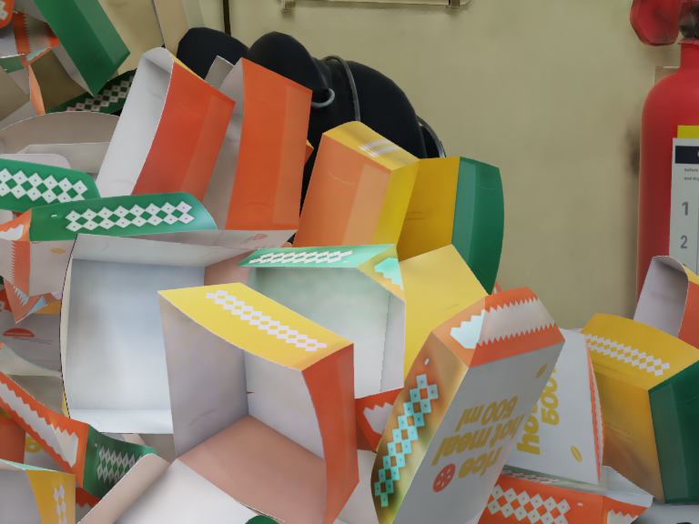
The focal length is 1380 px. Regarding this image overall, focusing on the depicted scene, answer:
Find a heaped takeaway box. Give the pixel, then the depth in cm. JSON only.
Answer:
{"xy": [286, 454], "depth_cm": 74.3}

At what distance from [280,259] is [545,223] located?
2.470 feet

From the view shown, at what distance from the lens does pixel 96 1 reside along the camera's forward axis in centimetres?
110.3

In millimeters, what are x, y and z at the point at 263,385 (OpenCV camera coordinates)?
(-47, 67, 748)

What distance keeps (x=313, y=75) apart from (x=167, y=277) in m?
0.30

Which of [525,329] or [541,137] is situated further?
[541,137]

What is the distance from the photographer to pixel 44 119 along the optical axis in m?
1.02

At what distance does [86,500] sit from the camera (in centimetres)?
82.1

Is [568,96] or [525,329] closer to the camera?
[525,329]

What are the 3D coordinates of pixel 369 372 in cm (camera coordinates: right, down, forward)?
(1.0, 5.8, 72.4)

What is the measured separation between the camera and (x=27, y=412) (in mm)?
696

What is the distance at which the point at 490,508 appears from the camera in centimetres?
83.8

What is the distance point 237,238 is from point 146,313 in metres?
0.07

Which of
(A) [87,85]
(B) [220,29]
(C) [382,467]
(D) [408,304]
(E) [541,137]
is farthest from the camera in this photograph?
(E) [541,137]

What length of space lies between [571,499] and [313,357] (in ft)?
0.84

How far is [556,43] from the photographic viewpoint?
143.5 centimetres

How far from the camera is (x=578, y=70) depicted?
145.2cm

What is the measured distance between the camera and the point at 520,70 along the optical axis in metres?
1.42
